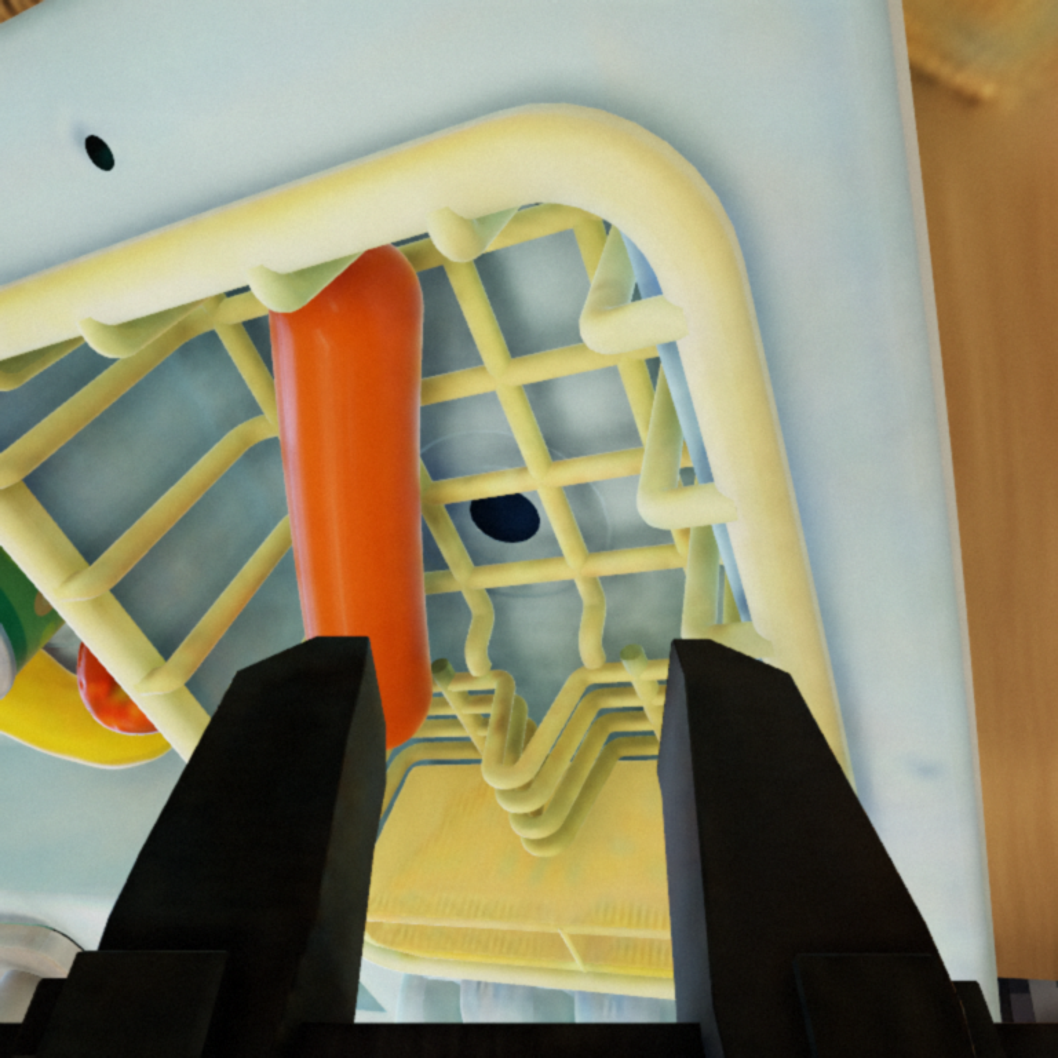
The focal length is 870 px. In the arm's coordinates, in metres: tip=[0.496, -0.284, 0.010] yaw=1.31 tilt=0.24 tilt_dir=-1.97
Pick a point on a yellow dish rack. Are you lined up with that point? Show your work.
Yellow dish rack: at (478, 894)
Spot straight below the gripper: (627, 375)
Offset right in the picture: about -0.018 m
Offset up in the picture: about -0.107 m
Picture right, in the arm's axes = (cos(yaw), sin(yaw)) = (cos(1.31), sin(1.31)) = (0.258, 0.966)
Picture up, in the arm's axes = (-sin(yaw), cos(yaw)) = (-0.966, 0.258)
Move = offset right * picture right + offset up * picture up = -0.018 * (0.258, 0.966) + (-0.107) * (-0.966, 0.258) = (0.099, -0.045) m
New position = tip + move = (0.496, -0.284) + (0.099, -0.045) = (0.595, -0.329) m
Length of the move = sqrt(0.099^2 + (-0.045)^2) = 0.109 m
Lined up (within 0.02 m)? 0.109 >= 0.02, so no
